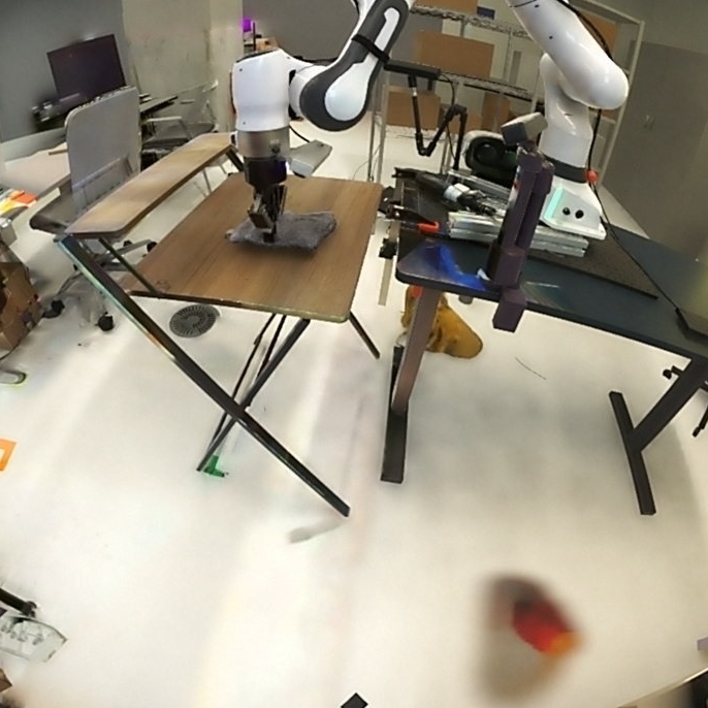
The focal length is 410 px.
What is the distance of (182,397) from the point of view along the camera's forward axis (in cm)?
138.7

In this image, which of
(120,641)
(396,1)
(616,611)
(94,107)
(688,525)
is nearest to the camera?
(396,1)

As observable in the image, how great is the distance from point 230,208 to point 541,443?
4.214 feet

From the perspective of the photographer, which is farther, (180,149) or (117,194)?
(180,149)

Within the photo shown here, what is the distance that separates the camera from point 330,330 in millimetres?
1705

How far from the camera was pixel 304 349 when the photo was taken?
5.296 ft

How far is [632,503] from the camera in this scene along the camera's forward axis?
4.040ft

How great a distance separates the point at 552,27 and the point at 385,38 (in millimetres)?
350

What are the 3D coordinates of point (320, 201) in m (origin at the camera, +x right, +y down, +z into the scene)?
(-0.077, -0.384, 0.985)

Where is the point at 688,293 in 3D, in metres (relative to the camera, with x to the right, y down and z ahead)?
(0.939, -0.193, 0.882)

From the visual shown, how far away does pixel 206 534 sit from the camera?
1.046 meters

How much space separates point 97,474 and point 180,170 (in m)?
0.985

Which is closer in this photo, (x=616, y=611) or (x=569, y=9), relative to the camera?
(x=569, y=9)

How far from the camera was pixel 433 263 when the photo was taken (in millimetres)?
736

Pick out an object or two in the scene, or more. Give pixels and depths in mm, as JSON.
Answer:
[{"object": "gray cloth", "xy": [317, 230], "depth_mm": 765}]

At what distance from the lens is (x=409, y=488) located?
4.015ft

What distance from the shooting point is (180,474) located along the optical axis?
3.845 ft

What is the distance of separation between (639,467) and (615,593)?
0.526m
